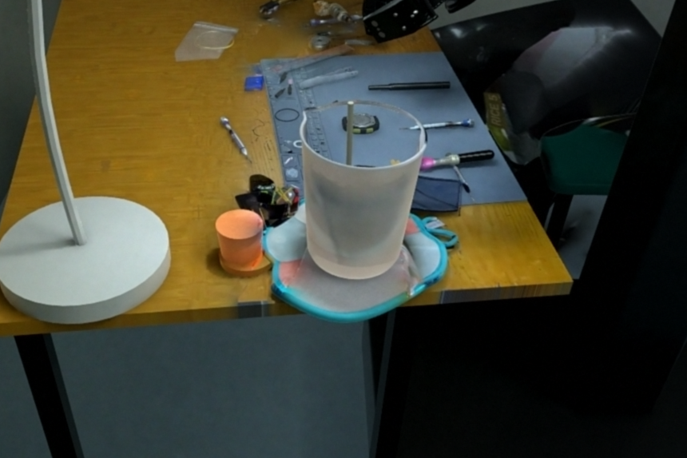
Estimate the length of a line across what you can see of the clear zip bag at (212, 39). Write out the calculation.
Real size ~ 8.0 cm
Edge pixels: (181, 42), (233, 38)
Size in pixels = sqrt((233 - 181)**2 + (42 - 38)**2) = 52 px
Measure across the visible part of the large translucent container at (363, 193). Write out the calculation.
Real size ~ 17.7 cm
Edge pixels: (363, 100), (363, 278)
Size in pixels = 278 - 100 = 178 px
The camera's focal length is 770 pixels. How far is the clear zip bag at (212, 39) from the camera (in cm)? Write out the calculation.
Distance = focal length * real size / size in pixels = 770 * 8.0 / 52 = 118.5 cm
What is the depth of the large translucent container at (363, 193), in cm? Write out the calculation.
Distance = focal length * real size / size in pixels = 770 * 17.7 / 178 = 76.6 cm
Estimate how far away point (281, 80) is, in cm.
110.7
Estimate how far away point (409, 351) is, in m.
0.895
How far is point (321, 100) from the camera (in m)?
1.075
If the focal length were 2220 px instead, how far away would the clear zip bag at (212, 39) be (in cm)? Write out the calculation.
Distance = focal length * real size / size in pixels = 2220 * 8.0 / 52 = 341.5 cm
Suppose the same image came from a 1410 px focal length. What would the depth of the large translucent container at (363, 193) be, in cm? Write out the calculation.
Distance = focal length * real size / size in pixels = 1410 * 17.7 / 178 = 140.2 cm
